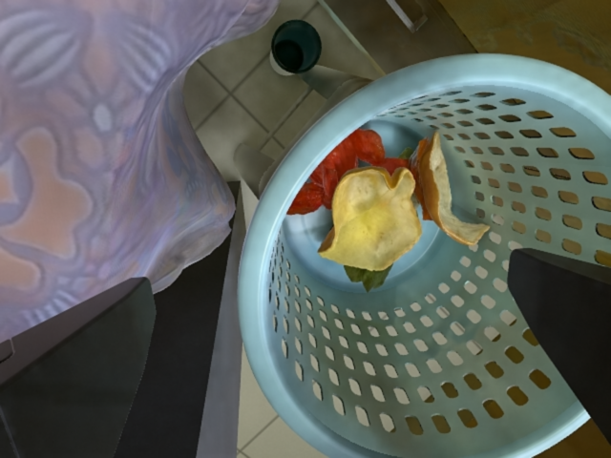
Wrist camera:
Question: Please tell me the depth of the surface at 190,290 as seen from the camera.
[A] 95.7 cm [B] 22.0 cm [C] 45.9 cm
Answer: [C] 45.9 cm

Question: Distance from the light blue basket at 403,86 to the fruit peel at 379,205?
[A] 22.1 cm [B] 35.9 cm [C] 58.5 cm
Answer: [A] 22.1 cm

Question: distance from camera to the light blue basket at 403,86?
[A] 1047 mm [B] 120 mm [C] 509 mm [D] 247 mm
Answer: [D] 247 mm

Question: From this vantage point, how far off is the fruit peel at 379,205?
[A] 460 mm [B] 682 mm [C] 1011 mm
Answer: [A] 460 mm

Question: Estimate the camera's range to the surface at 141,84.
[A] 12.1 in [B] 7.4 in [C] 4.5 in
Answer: [B] 7.4 in

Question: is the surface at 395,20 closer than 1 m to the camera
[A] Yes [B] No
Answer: [A] Yes

